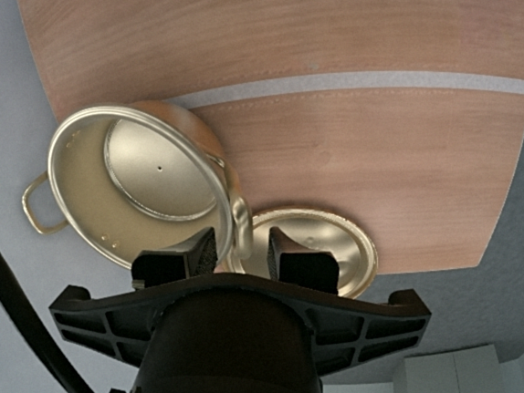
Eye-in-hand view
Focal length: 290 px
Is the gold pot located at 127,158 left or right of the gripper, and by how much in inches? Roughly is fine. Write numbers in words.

Left four inches.

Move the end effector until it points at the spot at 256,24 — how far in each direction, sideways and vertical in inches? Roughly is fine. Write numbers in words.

Right zero inches, then up six inches.

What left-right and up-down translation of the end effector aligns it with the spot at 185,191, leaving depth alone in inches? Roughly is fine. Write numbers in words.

Left two inches, then up zero inches.

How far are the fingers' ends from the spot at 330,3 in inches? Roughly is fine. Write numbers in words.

Seven inches.

